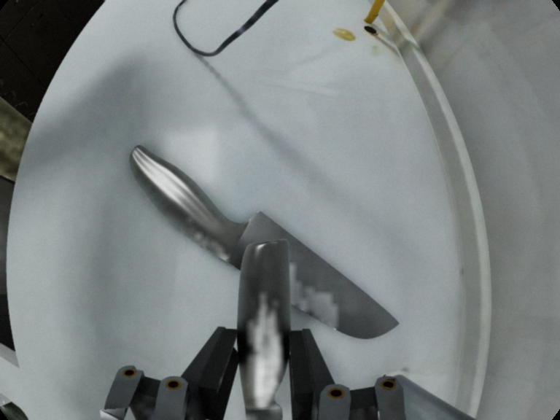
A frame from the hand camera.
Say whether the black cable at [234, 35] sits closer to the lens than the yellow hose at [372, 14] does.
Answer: Yes
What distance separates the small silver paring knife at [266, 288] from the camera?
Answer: Around 4.7 inches.
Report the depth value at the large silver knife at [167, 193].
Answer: About 7.1 inches.
